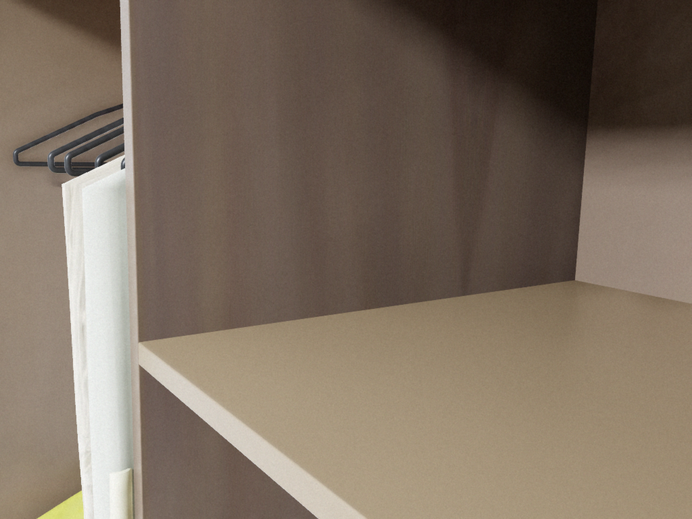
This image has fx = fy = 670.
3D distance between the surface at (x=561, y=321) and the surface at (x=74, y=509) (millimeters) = 706
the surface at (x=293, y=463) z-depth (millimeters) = 266
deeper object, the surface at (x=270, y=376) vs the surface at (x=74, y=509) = surface at (x=74, y=509)
